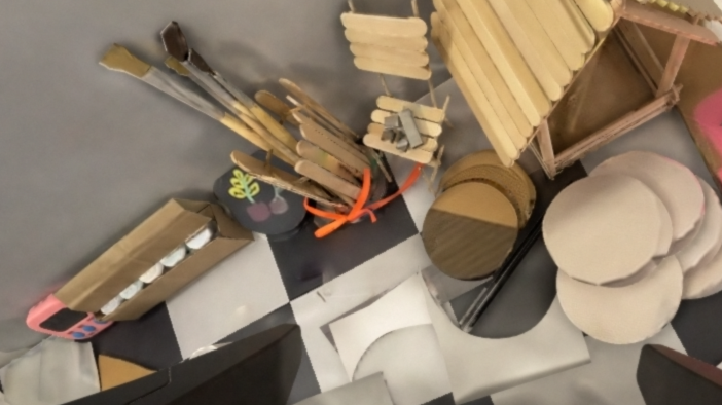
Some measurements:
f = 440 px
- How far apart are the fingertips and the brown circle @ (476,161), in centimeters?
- Roughly 25.2 centimeters
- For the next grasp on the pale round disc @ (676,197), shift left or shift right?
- Right
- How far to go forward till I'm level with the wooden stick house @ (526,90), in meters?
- Roughly 0.143 meters
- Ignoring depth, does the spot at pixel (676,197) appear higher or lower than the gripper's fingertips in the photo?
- Higher
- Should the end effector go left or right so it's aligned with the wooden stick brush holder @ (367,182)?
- Left
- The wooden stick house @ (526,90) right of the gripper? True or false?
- True
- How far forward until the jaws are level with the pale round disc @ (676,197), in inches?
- Roughly 7.5 inches
